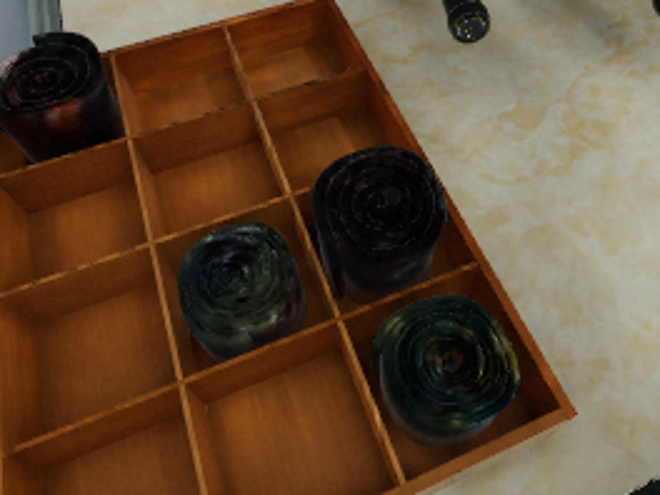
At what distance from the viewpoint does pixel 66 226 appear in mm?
408

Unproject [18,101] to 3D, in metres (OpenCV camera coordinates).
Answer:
(-0.191, -0.096, 0.364)

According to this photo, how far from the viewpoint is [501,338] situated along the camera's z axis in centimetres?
29.8

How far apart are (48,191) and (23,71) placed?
81 millimetres

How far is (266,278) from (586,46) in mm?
346

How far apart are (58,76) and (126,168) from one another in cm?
7.4

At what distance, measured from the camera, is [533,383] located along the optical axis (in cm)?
31.0

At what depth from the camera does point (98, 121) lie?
38.5 centimetres

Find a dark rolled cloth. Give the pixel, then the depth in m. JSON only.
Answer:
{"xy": [451, 393], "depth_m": 0.288}

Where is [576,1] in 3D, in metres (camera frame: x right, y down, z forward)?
(0.229, -0.231, 0.485)

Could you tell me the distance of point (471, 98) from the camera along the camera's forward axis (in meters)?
0.44

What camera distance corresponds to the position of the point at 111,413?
306 mm

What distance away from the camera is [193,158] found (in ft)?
1.39

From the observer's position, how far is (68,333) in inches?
14.68

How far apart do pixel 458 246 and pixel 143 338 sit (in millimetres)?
197
